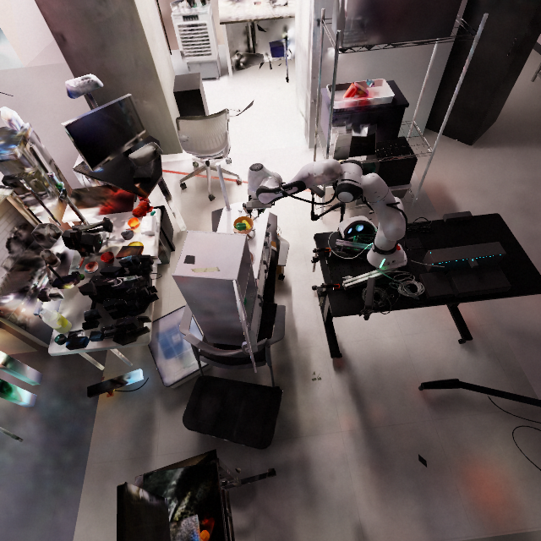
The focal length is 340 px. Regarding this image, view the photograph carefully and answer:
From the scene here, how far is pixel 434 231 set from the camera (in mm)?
2180

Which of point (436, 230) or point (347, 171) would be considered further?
point (436, 230)

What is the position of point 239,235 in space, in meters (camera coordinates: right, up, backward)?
(-0.143, 0.163, -1.588)

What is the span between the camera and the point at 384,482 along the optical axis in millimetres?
2060

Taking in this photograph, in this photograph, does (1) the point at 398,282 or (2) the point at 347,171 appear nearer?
(2) the point at 347,171

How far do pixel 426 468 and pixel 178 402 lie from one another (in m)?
1.651

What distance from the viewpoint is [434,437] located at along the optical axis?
7.157 ft

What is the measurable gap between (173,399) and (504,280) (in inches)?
87.35

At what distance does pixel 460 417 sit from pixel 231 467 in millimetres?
1519

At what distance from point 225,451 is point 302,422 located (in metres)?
0.533

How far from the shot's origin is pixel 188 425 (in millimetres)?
2038

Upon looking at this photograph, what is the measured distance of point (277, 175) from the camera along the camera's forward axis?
1.722 meters

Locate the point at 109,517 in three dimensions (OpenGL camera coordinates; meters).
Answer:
(-0.961, -1.476, -2.041)

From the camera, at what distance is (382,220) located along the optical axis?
1.655 metres

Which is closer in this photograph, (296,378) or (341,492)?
(341,492)

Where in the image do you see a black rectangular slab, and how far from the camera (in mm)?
[237,421], 2055 mm

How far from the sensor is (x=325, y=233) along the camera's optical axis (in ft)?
7.253

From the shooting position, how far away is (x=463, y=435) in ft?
7.142
